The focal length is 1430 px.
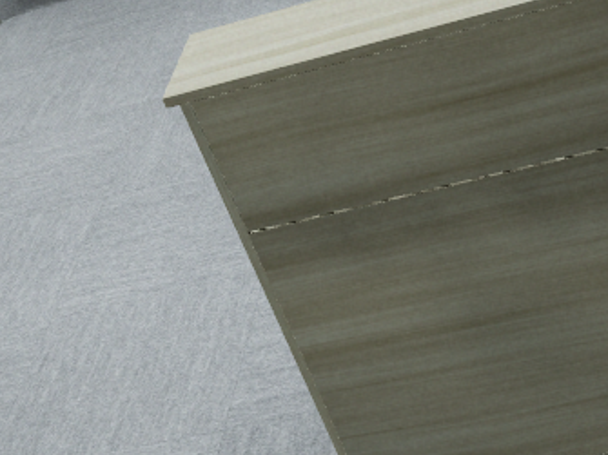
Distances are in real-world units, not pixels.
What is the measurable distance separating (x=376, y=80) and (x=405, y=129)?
0.153ft

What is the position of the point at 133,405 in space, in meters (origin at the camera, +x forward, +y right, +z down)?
(2.736, -0.325, 0.339)

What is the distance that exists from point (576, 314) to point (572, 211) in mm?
101

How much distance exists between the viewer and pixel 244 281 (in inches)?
116.99

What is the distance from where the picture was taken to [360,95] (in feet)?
3.529

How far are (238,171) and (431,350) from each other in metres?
0.228

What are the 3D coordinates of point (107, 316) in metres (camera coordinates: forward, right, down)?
(3.049, -0.415, 0.189)

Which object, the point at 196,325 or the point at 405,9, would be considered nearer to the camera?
the point at 405,9

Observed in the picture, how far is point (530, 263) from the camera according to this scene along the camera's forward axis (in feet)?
3.729

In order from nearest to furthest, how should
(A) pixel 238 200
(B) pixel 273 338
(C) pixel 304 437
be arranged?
(A) pixel 238 200, (C) pixel 304 437, (B) pixel 273 338

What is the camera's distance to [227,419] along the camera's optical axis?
258.9cm

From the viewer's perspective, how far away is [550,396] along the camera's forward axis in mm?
1209

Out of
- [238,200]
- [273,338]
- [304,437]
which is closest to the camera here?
[238,200]

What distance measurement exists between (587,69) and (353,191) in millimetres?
208

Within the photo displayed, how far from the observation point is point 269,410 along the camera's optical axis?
2567 mm

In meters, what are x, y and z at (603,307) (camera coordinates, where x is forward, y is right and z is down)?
(1.151, 0.244, 0.065)

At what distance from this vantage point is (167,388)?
274.1cm

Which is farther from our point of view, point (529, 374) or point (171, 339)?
point (171, 339)

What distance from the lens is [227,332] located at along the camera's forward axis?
9.289 feet

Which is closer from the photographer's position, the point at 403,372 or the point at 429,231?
the point at 429,231

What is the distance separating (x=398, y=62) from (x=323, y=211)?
14.6 centimetres

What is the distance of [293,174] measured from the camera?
1.122 m

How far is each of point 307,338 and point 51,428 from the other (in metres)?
1.661
